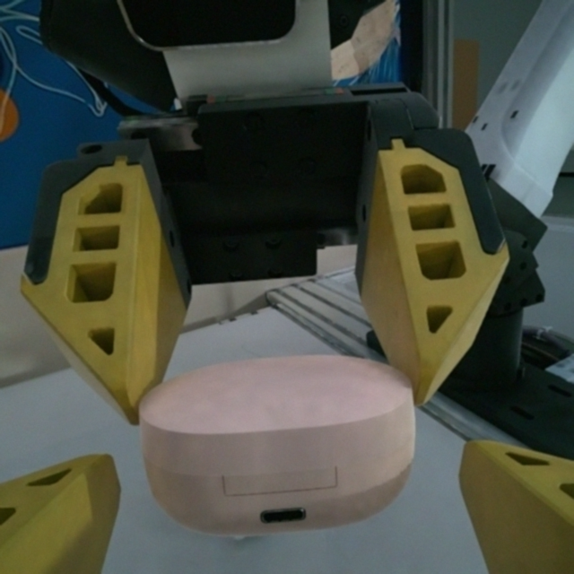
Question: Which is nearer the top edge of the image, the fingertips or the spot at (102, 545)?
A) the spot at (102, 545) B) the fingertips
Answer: B)

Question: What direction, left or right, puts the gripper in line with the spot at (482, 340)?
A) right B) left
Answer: A)

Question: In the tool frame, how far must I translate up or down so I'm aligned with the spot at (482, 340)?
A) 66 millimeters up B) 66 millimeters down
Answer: B)

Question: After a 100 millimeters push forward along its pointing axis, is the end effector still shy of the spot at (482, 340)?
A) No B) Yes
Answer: B)

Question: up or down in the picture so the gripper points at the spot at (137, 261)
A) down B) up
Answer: B)

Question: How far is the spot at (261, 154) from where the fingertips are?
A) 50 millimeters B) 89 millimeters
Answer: B)

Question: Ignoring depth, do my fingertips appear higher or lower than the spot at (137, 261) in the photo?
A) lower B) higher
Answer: A)

